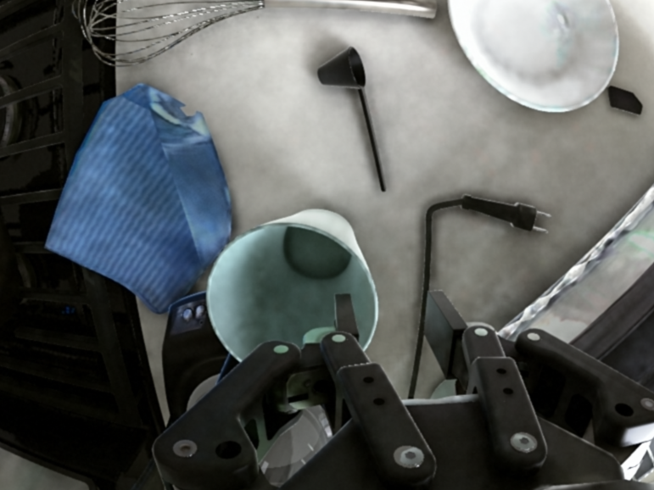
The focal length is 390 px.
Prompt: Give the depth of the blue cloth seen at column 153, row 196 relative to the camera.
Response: 0.298 m

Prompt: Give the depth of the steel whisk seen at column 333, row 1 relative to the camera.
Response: 0.243 m

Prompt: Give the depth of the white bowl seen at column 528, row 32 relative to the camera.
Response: 0.248 m

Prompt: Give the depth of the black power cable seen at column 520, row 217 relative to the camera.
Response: 0.277 m

